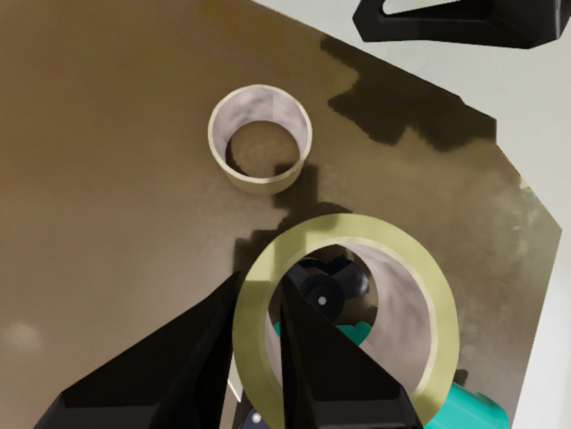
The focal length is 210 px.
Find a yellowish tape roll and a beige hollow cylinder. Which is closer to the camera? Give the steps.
Yellowish tape roll: pixel (398, 343), depth: about 11.1 cm
Beige hollow cylinder: pixel (256, 105), depth: about 19.6 cm
Compare the depths: 11.1 < 19.6
Closer: yellowish tape roll
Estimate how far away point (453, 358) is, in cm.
9.2
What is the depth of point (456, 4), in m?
0.085
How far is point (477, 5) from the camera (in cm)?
8.0
